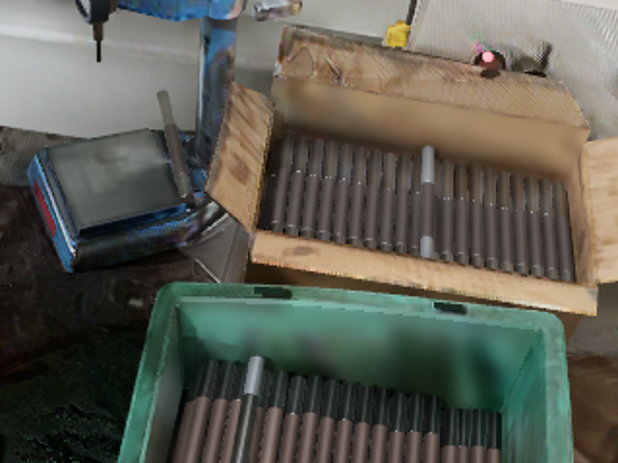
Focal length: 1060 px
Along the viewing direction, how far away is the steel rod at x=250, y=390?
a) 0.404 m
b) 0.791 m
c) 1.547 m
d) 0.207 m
b
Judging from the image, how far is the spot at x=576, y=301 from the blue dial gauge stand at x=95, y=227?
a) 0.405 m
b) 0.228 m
a
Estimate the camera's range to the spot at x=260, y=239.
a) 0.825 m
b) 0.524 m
a
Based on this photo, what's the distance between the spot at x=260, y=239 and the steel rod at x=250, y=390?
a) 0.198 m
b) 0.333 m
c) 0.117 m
c
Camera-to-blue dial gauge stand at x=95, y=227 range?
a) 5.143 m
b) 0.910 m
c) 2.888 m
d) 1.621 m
b
